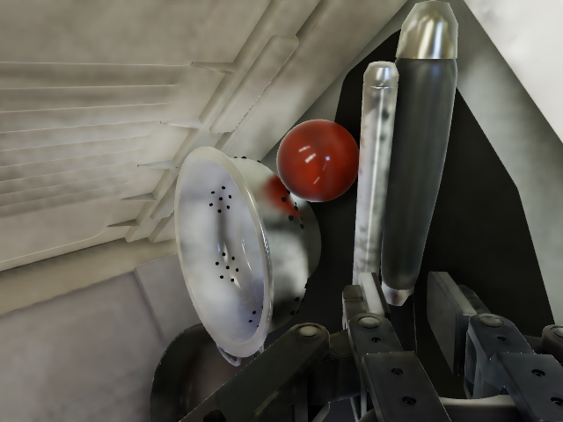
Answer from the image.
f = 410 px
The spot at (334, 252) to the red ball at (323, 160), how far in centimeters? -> 6.9 cm
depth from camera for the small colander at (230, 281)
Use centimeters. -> 24.3 cm
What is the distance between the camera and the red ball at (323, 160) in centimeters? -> 17.0 cm
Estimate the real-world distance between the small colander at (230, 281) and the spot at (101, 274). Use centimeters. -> 10.2 cm
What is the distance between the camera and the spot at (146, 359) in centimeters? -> 27.8 cm
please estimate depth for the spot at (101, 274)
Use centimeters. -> 28.4 cm
